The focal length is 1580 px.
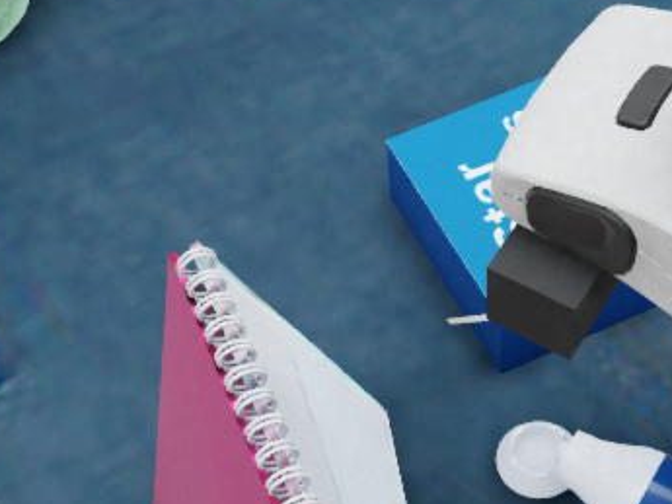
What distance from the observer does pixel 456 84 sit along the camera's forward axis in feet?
2.241

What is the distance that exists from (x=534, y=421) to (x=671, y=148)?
24.2 centimetres

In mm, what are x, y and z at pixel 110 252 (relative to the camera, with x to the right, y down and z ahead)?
(-92, 0, 647)

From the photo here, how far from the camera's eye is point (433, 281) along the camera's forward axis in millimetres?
629

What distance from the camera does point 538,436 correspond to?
1.919 ft

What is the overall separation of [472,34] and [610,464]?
233 millimetres

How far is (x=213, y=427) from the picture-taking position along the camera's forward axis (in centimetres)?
44.7

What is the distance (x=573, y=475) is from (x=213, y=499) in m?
0.146

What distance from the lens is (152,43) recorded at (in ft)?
2.320

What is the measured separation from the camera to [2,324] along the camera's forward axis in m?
0.631

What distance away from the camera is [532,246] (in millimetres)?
395

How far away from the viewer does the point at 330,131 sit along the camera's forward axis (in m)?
0.674

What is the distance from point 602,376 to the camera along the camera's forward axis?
0.600m

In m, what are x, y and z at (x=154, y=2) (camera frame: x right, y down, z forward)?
(-0.082, -0.113, 0.721)

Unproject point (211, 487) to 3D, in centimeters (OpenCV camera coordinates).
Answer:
(-3.6, 6.9, 46.5)
